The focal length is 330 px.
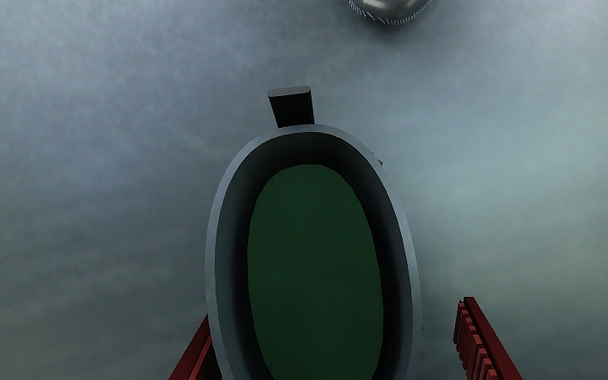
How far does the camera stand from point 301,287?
11.4 cm

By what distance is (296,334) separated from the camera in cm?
11.3

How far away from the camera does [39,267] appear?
248 millimetres

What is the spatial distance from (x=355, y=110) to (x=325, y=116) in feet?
0.07

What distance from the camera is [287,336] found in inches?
4.45

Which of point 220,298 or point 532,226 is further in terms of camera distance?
point 532,226

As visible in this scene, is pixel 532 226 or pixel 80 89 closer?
pixel 532 226

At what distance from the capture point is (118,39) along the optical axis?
0.26 metres

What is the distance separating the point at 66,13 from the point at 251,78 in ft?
0.46

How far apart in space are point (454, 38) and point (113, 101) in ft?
0.84

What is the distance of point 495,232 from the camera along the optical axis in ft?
0.75

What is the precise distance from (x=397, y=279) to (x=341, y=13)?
0.693ft

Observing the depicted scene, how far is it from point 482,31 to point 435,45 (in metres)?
0.04

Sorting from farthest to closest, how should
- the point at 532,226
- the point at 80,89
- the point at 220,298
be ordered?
the point at 80,89, the point at 532,226, the point at 220,298

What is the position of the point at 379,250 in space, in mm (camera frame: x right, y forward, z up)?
(31, 130, -23)

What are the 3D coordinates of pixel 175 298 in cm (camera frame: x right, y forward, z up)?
(-8.3, 24.0, -7.1)

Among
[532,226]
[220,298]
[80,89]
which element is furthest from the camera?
[80,89]

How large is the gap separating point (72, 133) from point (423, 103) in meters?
0.25

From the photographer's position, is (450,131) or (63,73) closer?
(450,131)

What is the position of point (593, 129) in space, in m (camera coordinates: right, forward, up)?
(0.222, 0.227, 0.046)

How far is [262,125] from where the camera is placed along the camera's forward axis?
0.24 m

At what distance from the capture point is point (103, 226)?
0.25 meters

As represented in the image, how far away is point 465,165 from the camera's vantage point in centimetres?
23.2
